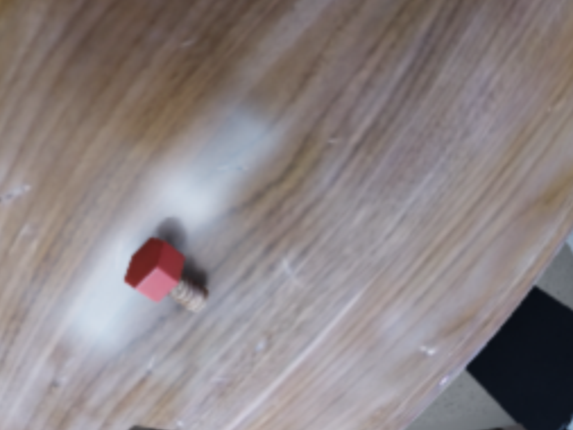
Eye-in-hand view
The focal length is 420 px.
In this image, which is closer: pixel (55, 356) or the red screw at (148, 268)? red screw at (148, 268)
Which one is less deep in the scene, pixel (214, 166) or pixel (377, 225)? pixel (214, 166)
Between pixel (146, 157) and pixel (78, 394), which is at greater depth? pixel (78, 394)
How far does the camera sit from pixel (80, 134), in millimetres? 152
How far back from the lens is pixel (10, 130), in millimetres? 144
